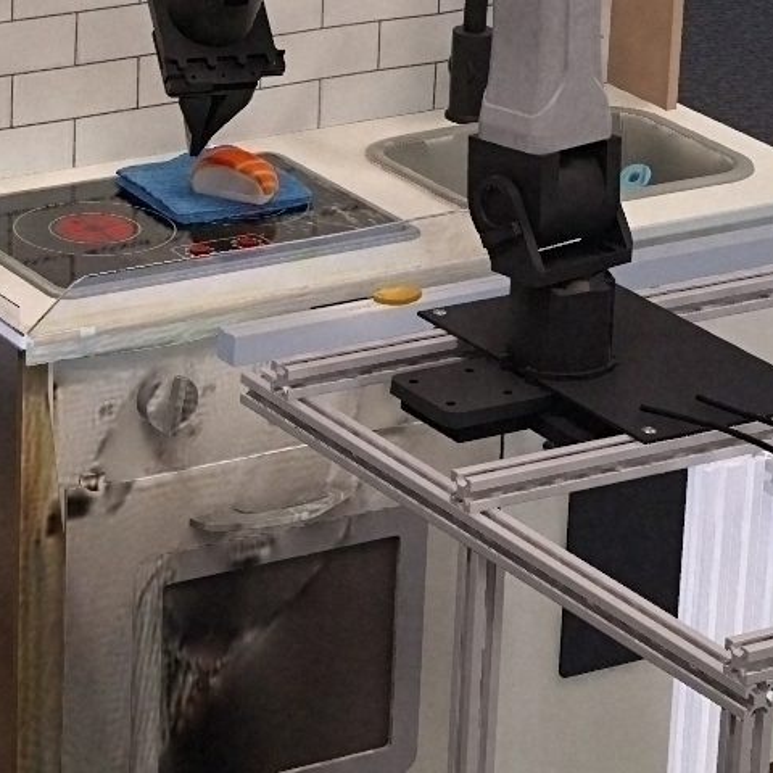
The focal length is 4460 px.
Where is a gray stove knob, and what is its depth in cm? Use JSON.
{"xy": [163, 413], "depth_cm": 283.5}
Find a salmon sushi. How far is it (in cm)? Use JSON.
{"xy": [237, 171], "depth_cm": 297.9}
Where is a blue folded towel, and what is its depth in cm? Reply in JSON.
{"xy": [169, 192], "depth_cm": 299.6}
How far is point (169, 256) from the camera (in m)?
2.903
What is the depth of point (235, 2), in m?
2.819
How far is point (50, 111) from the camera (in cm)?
305.7
